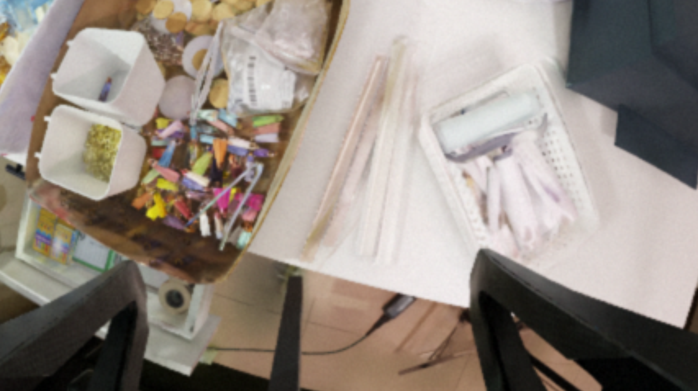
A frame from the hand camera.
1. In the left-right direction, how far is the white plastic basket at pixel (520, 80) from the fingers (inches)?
9.9 inches to the right or so.
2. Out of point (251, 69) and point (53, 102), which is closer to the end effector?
The answer is point (251, 69).
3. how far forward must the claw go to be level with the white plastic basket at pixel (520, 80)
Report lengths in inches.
11.8 inches in the pointing direction.
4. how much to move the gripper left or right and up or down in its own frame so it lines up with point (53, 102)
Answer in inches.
Move 10.6 inches to the left and 0.7 inches down.
